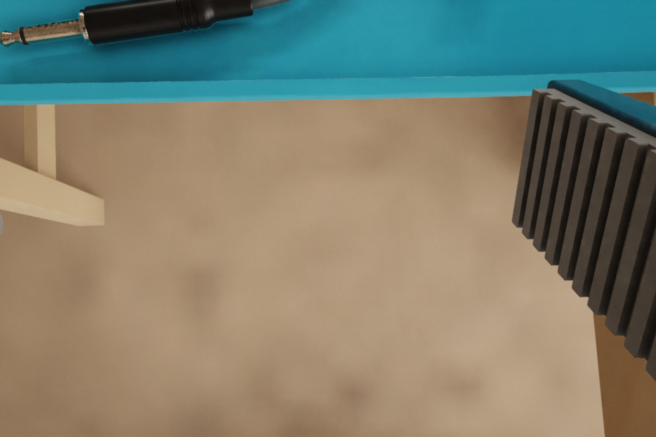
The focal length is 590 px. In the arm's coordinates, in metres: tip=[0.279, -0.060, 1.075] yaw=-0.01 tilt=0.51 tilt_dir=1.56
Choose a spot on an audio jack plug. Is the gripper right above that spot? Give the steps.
Audio jack plug: at (30, 38)
Going straight down, the gripper lands at: (273, 256)
Error right in the picture ~ -0.080 m
Error up in the picture ~ 0.058 m
Picture right, in the arm's axes = (cos(yaw), sin(yaw)) = (cos(-0.01), sin(-0.01)) = (1.000, -0.010)
Picture up, in the arm's axes = (-sin(yaw), cos(yaw)) = (0.010, 1.000)
Move = error right * picture right + error up * picture up = -0.080 * (1.000, -0.010) + 0.058 * (0.010, 1.000) = (-0.079, 0.059) m
Target = tip + move = (0.279, -0.060) + (-0.079, 0.059) = (0.200, -0.001) m
Distance to move = sqrt((-0.079)**2 + 0.059**2) = 0.099 m
Lined up (within 0.02 m)? 0.099 >= 0.02, so no
